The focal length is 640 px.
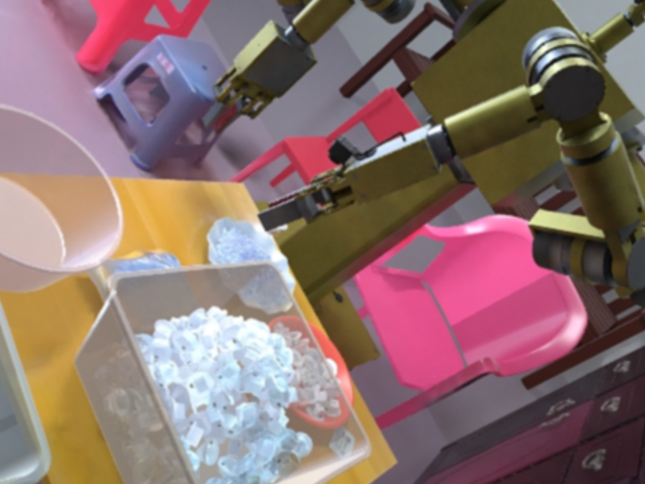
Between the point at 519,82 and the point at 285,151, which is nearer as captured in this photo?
the point at 519,82

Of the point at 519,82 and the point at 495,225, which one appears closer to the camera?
the point at 519,82

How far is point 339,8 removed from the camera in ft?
3.134

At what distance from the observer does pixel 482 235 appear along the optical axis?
6.640 feet

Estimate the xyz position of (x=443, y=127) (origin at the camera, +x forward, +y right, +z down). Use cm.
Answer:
(70.1, 13.2, -12.4)

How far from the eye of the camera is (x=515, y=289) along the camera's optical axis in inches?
78.07

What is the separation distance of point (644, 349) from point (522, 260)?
419 millimetres

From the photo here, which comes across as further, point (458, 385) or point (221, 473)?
point (458, 385)

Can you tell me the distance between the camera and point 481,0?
118.9cm

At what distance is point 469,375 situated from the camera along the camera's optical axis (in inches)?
64.54

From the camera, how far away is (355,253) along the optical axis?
1.380m

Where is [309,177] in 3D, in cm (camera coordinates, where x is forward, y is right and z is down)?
(197.2, -3.9, -19.9)

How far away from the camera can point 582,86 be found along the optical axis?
63.7 cm

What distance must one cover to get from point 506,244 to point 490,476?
75.5 centimetres

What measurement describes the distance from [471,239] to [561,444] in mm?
749

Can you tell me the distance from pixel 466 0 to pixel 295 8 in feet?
1.090

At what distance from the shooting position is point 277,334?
904mm

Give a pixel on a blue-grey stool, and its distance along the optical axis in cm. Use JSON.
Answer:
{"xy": [193, 95], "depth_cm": 179.1}
